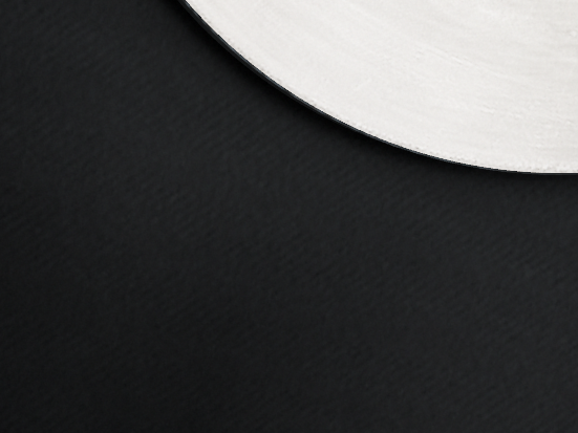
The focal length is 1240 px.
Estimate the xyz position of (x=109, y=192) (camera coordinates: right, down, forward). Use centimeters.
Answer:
(-2.5, -0.3, 17.2)

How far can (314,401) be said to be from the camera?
0.591 feet

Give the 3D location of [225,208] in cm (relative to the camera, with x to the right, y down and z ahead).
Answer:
(-0.9, -0.1, 17.5)

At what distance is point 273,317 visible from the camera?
0.178 meters

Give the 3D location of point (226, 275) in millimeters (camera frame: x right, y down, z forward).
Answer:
(-9, 8, 176)

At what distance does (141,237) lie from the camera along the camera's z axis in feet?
0.569

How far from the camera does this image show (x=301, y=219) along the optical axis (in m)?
0.176

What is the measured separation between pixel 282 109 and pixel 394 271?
28 mm

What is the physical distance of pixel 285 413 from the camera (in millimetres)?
180

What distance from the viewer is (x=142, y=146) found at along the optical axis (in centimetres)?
17.2

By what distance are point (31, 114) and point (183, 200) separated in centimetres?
2.4

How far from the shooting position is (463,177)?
179mm

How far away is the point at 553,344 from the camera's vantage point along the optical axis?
7.25 inches

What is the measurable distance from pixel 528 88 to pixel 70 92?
0.062 meters

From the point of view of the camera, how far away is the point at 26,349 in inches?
6.81
